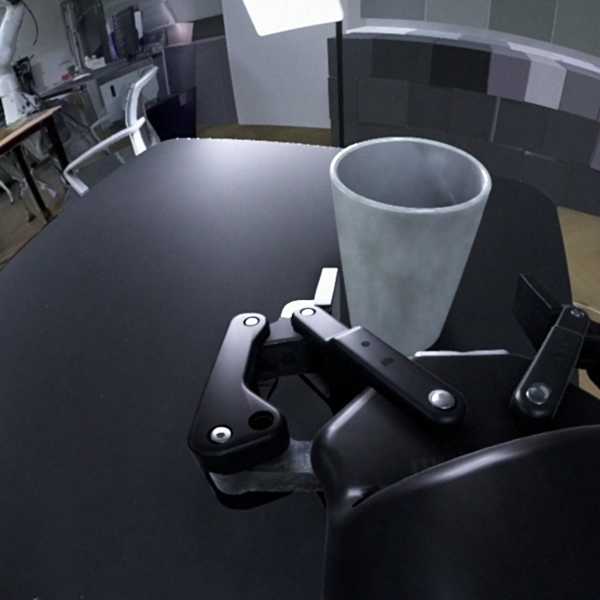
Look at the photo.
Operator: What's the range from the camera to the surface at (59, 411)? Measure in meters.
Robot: 0.238 meters
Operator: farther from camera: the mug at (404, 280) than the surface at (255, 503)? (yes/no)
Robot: yes
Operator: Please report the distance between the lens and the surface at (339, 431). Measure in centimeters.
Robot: 7.5 centimeters
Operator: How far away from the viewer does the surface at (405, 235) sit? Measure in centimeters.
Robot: 14.8 centimeters
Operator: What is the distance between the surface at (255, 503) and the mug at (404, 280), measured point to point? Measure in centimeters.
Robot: 12.7 centimeters
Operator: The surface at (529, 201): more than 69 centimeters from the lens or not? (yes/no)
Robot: no
